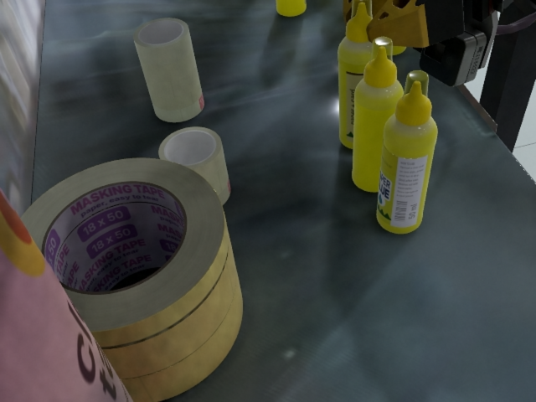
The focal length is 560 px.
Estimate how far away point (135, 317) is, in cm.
27.0
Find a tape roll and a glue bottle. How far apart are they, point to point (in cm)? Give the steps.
Tape roll: at (168, 388), depth ≈ 32.0 cm
Glue bottle: at (409, 138), depth ≈ 33.4 cm
Offset across the image ≈ 20.1 cm
Depth offset = 33.4 - 32.0 = 1.4 cm
Straight-line distance = √(offset across the image² + depth offset²) = √(20.1² + 1.4²) = 20.1 cm
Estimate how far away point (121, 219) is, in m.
0.354
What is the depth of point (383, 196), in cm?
38.0
